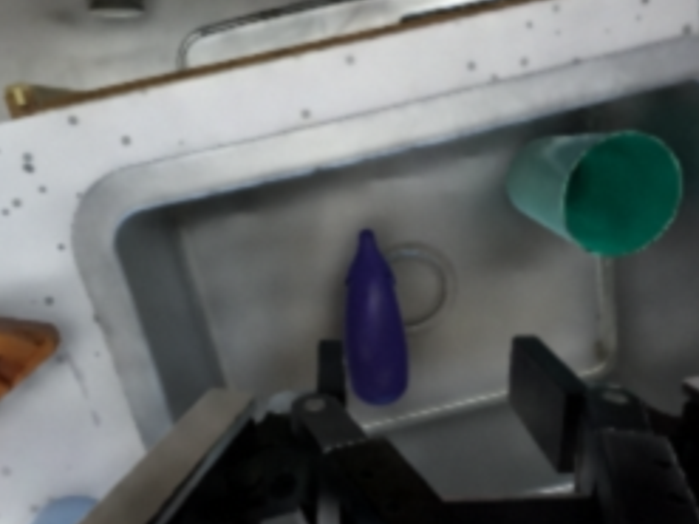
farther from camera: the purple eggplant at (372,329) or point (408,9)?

point (408,9)

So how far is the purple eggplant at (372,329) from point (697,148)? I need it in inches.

5.9 in

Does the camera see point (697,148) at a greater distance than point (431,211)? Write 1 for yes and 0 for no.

0

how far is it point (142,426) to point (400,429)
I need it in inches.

5.6 in

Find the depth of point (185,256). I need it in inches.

10.8 in

